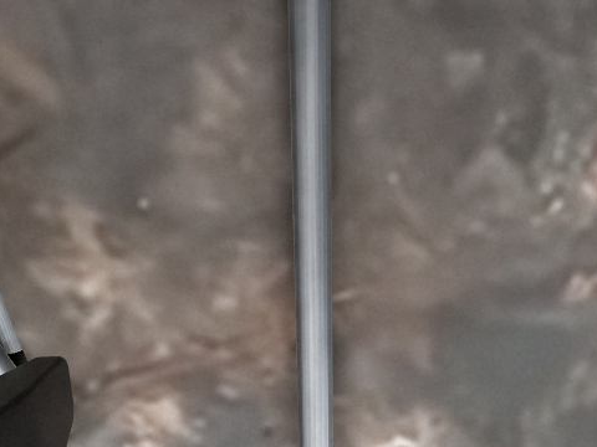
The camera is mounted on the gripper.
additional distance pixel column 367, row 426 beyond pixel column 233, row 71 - 2.0 centimetres
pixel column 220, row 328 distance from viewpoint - 12.7 centimetres
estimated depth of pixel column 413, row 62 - 11.2 centimetres
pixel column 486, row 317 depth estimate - 12.6 centimetres
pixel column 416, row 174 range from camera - 11.8 centimetres
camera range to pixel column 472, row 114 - 11.5 centimetres
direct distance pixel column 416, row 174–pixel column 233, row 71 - 3.3 centimetres
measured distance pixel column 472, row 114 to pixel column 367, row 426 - 5.8 centimetres
